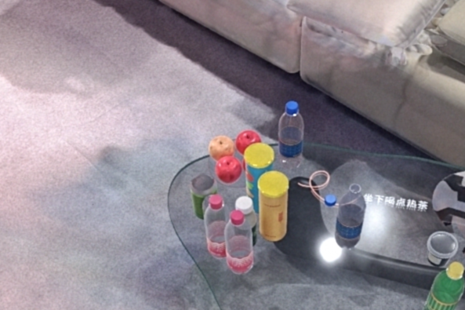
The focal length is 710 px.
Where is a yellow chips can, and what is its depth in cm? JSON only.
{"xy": [276, 224], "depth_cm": 172.3}
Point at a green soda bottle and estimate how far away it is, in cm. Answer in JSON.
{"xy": [441, 289], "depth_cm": 148.9}
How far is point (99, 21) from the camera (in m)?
2.863
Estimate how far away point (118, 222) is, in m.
2.305
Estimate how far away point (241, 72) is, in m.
2.655
